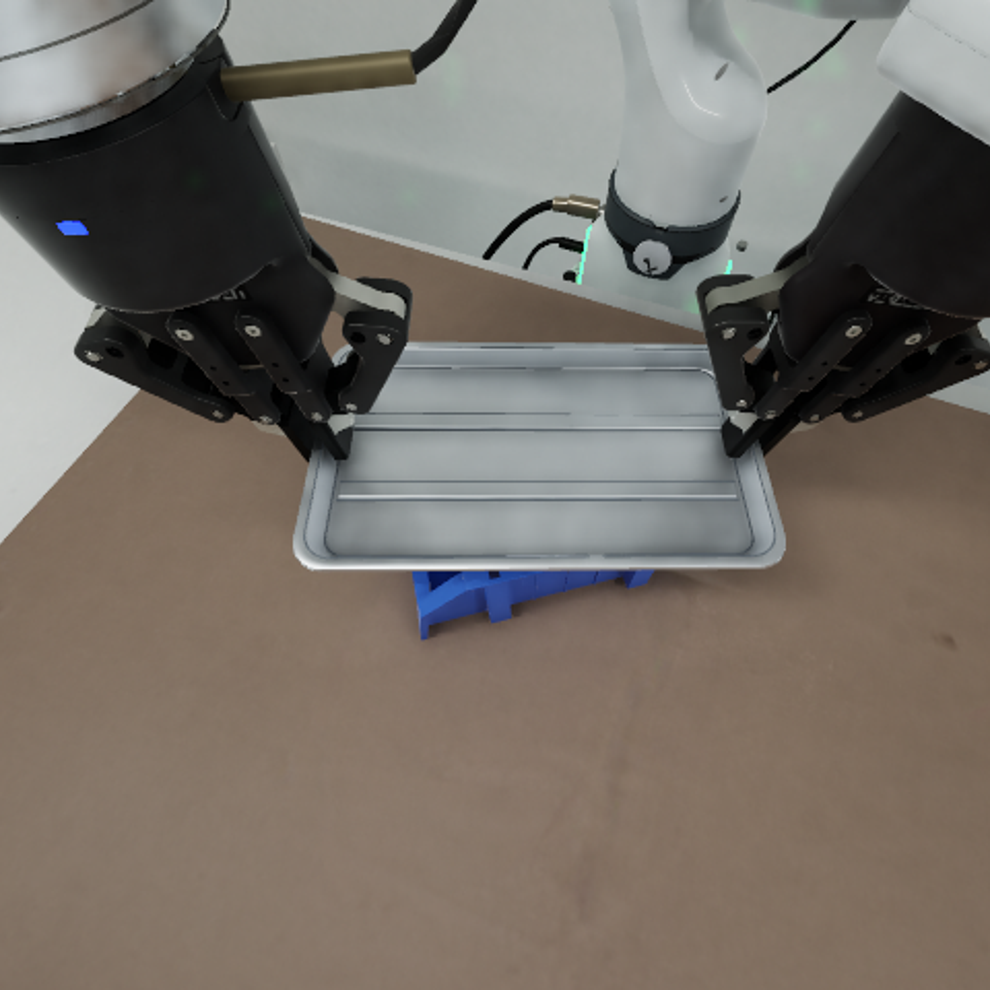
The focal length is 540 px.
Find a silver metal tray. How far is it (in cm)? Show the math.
Pixel: (588, 467)
Endpoints: (311, 456), (763, 456)
Apparent size = 763 − 311 = 452 px
True size ≈ 23.5 cm
Distance = focal length × true size / apparent size = 540 × 23.5 / 452 = 28.1 cm
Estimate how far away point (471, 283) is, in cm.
48.8
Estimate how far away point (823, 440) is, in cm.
41.4
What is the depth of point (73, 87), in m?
0.109
